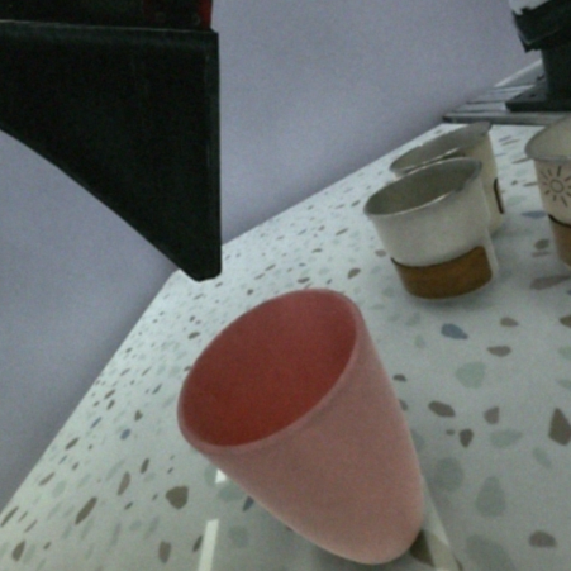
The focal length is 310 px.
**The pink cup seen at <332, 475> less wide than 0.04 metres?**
No

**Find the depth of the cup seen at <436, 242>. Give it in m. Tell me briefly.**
0.207 metres, roughly.

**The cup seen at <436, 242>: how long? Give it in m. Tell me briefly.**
around 0.108 metres

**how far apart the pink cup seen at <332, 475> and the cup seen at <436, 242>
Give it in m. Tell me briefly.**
Around 0.174 metres, point to point.

